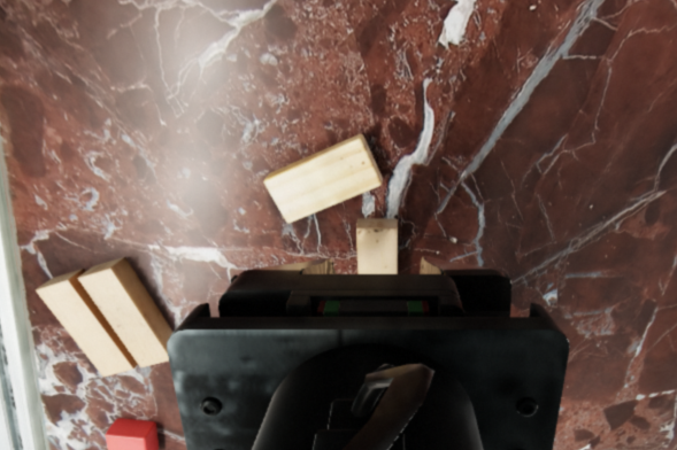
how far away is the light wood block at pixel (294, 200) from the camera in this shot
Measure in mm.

It's about 218 millimetres away.

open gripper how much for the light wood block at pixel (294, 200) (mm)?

The light wood block at pixel (294, 200): about 30 millimetres.

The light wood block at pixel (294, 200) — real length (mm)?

That's around 60 millimetres.

